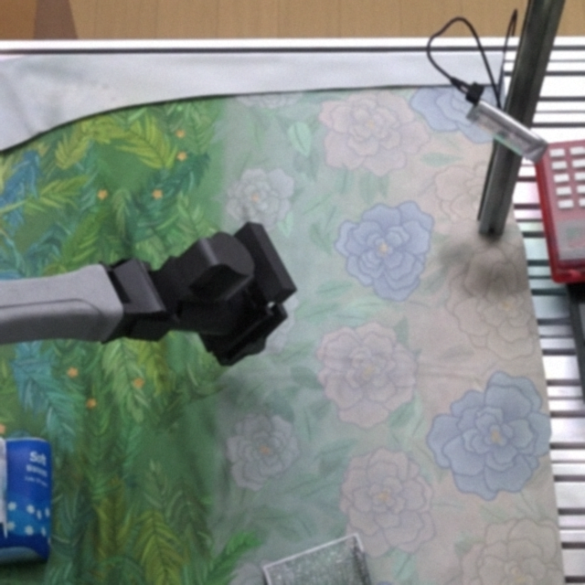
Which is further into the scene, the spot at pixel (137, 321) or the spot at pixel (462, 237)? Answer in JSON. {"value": "spot at pixel (462, 237)"}
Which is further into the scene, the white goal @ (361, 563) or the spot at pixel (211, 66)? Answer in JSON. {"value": "spot at pixel (211, 66)"}
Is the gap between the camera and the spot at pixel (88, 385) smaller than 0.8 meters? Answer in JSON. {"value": false}
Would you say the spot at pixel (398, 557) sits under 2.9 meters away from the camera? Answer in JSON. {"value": true}
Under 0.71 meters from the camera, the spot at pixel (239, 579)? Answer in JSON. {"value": false}
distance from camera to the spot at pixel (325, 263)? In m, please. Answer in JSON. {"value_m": 1.88}
